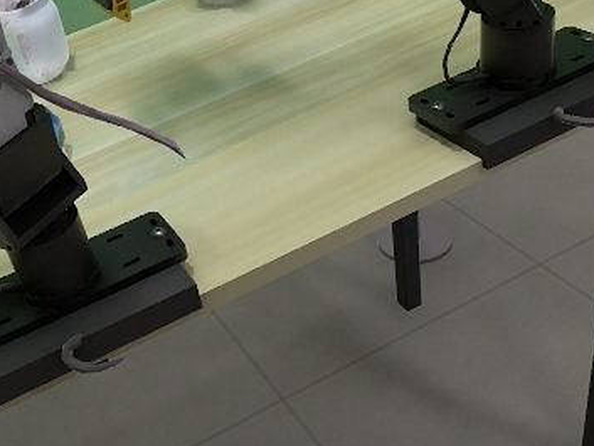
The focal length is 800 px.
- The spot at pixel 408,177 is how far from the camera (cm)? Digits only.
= 72.1
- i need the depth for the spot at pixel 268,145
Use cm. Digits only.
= 79.4
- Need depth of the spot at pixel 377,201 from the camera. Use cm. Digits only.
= 70.0
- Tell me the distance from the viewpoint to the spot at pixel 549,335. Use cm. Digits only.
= 155.1
